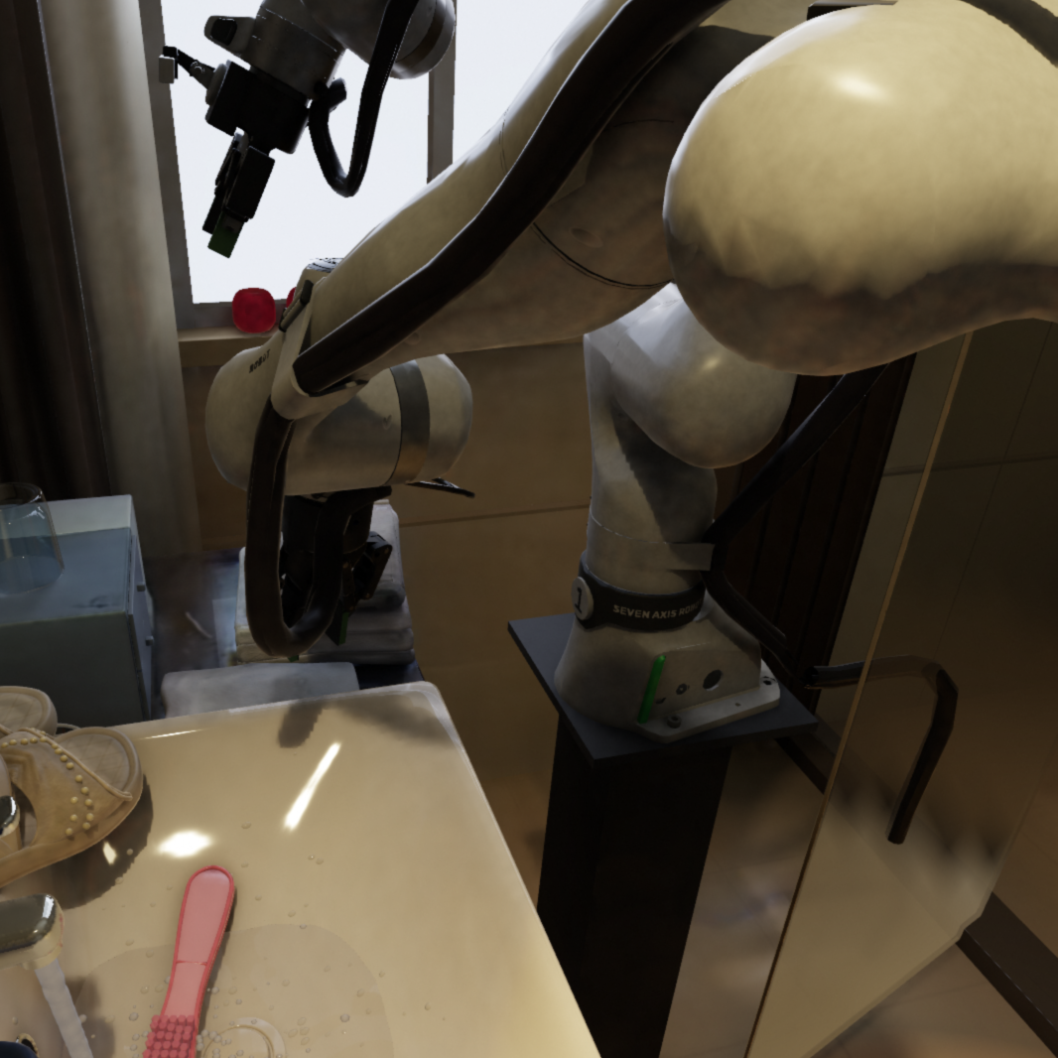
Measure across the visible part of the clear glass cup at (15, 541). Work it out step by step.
Actual size ≈ 10.4 cm
Edge pixels: (4, 483), (26, 592)
Size in pixels = √((26 − 4)² + (592 − 483)²) = 111 px
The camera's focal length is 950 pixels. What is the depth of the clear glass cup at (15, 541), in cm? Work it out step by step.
Distance = focal length × actual size / size in pixels = 950 × 10.4 / 111 = 89.0 cm
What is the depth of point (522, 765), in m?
1.87
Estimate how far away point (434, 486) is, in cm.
76.3
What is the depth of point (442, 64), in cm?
126.6
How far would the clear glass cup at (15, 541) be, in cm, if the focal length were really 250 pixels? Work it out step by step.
Distance = focal length × actual size / size in pixels = 250 × 10.4 / 111 = 23.4 cm
